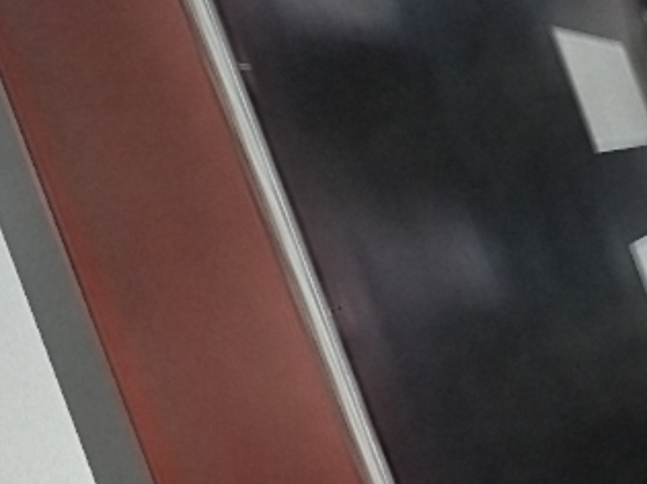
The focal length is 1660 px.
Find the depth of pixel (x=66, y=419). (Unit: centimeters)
58.4 cm.

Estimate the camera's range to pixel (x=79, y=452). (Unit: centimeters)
58.4 cm.

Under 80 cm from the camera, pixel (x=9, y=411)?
Yes.

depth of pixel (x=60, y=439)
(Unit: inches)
22.7 in.

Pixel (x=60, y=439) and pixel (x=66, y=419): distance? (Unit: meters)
0.011 m.

